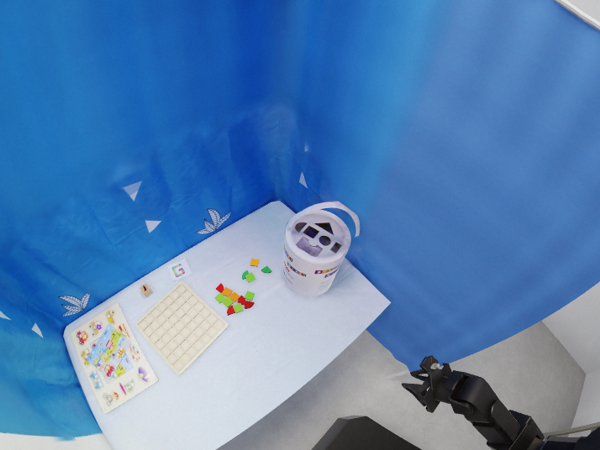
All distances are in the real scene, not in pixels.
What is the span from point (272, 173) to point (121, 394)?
901mm

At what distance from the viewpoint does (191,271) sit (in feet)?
2.718

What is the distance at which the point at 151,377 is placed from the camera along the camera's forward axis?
59.6 cm

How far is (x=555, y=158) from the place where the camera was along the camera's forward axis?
0.299 meters

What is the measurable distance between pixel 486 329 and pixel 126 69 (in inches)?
41.65

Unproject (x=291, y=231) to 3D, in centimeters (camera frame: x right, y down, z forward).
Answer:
(-2.3, 1.7, 71.2)

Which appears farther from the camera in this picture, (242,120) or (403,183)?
(242,120)

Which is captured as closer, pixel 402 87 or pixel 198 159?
pixel 402 87

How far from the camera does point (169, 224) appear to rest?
75.5 cm

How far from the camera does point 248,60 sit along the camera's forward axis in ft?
1.889

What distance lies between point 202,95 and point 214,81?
0.043 m

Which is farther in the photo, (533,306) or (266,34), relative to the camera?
(266,34)

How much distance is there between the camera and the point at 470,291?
583 millimetres

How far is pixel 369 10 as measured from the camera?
0.413 m

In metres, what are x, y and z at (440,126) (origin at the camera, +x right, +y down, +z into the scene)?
(0.277, -0.194, 0.455)

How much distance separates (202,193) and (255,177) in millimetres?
214

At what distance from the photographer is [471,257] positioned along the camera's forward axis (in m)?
0.539

